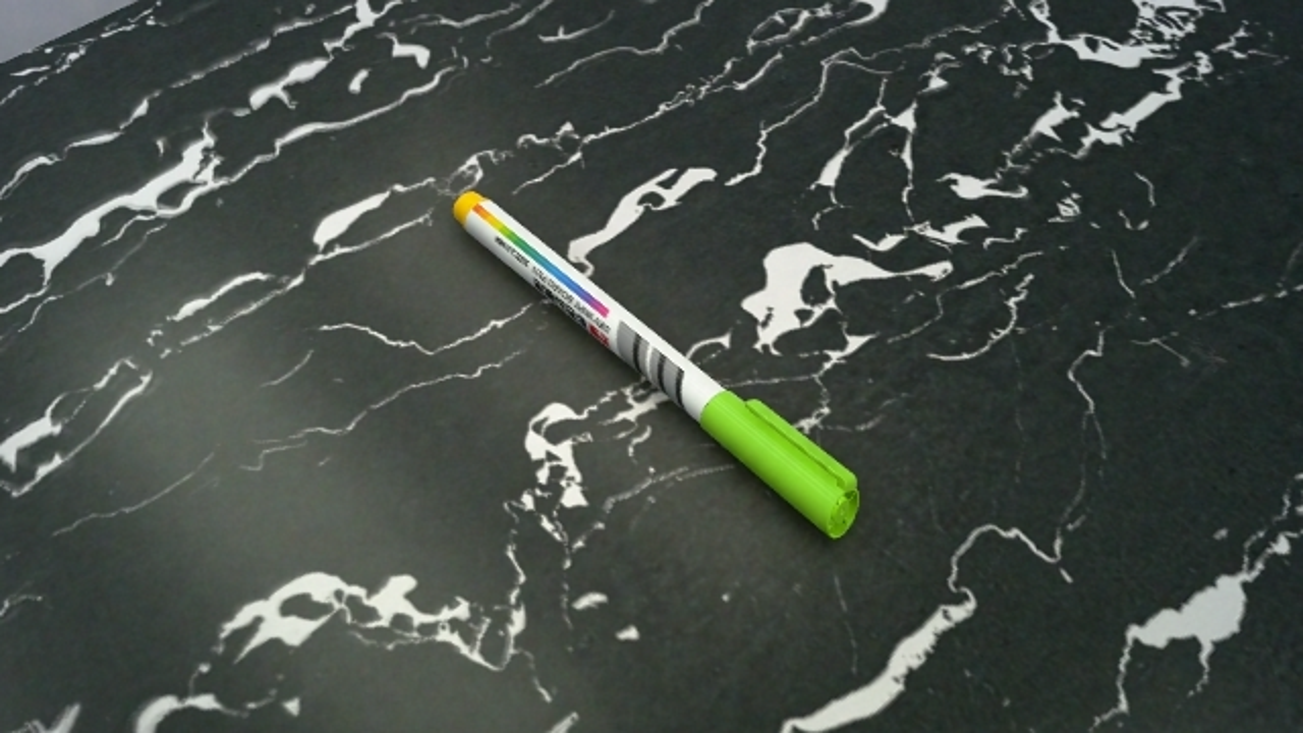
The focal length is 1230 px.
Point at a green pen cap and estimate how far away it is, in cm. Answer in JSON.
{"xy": [811, 469], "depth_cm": 27.0}
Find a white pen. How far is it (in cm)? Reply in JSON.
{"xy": [632, 345], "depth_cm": 29.9}
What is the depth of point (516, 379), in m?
0.307
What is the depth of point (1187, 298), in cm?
31.3
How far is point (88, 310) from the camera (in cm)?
33.0
